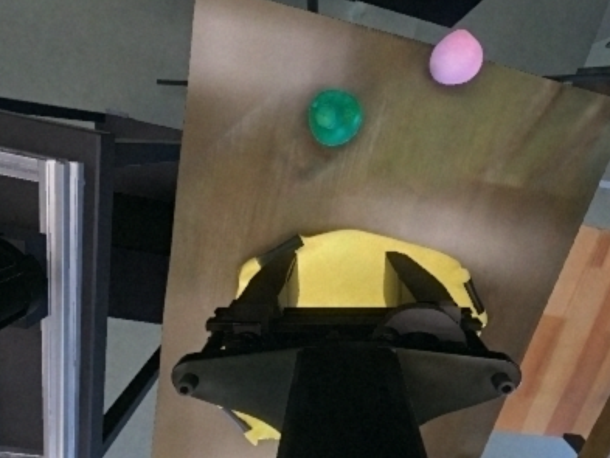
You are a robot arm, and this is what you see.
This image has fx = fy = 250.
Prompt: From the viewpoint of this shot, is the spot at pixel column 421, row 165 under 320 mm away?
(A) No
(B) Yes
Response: (B) Yes

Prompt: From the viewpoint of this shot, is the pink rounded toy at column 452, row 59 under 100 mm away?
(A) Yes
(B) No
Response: (B) No

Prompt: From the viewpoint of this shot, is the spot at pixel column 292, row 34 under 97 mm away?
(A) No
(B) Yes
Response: (A) No

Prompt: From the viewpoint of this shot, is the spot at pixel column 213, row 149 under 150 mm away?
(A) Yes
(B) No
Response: (B) No

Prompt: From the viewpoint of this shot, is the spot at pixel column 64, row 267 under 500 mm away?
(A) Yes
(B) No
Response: (A) Yes

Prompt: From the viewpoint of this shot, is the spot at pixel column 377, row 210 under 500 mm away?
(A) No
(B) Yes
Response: (B) Yes

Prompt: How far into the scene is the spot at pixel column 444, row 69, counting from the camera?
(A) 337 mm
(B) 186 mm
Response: (B) 186 mm

